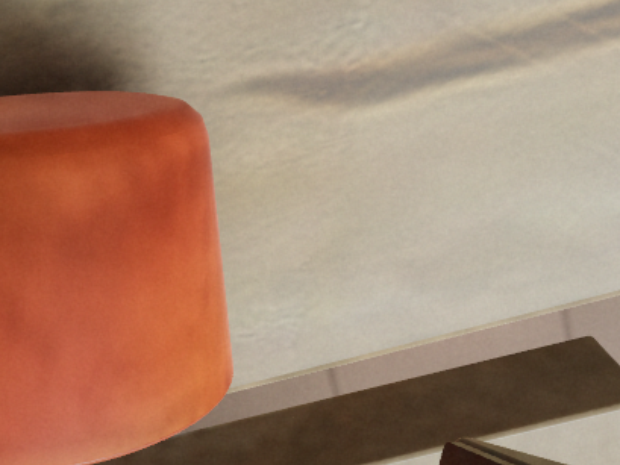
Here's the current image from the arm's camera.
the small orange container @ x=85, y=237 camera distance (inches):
5.4
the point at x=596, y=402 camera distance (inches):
12.5
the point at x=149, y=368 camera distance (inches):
5.8
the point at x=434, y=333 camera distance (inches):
9.1
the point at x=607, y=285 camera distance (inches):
9.2
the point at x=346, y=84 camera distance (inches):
8.0
